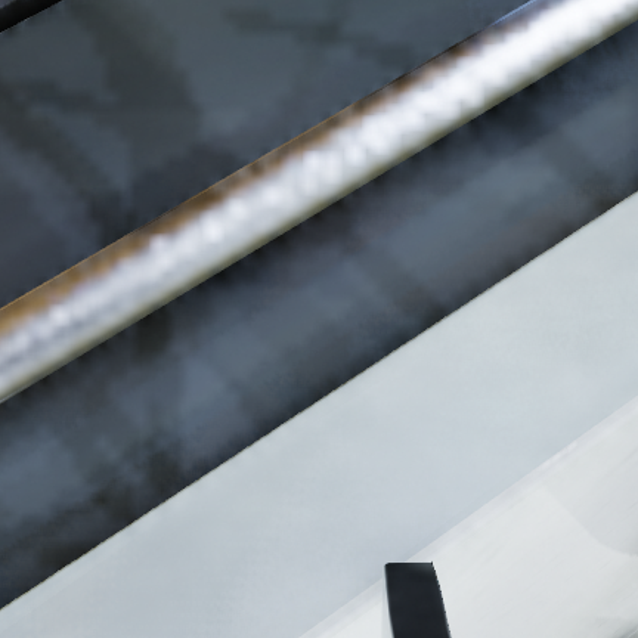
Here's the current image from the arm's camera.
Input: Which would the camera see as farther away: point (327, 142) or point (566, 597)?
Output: Point (566, 597).
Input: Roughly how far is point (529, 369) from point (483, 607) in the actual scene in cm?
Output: 6.4 centimeters.
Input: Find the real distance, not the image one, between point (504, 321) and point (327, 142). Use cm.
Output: 5.0 centimeters.
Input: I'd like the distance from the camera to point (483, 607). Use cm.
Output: 24.9 centimeters.
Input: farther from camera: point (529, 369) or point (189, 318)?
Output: Point (189, 318).
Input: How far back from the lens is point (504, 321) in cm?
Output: 21.9 centimeters.
